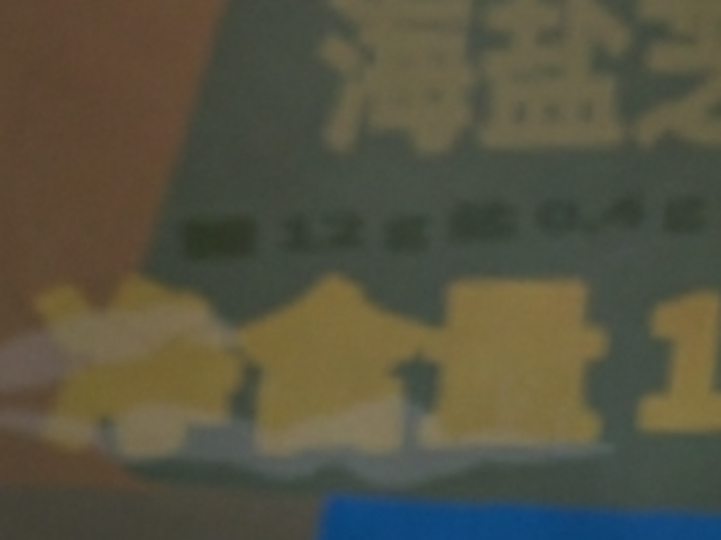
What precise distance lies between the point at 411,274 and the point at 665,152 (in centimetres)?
1.6

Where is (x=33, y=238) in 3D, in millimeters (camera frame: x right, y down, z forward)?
(-18, -2, 95)

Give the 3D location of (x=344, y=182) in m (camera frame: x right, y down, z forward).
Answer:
(-0.001, -0.005, 0.096)

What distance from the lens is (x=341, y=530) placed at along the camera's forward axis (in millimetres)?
102

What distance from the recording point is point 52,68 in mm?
93

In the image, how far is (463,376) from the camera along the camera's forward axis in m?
0.100

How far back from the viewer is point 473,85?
0.095 m

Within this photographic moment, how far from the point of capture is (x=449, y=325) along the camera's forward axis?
0.099 m

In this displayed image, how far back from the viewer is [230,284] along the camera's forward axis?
0.097 metres

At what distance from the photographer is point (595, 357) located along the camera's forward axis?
101mm

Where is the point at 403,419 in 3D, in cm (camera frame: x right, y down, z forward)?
(0.3, 0.9, 10.1)

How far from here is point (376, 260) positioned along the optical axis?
98 mm

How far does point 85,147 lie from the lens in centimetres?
9.4

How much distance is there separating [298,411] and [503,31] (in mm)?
25
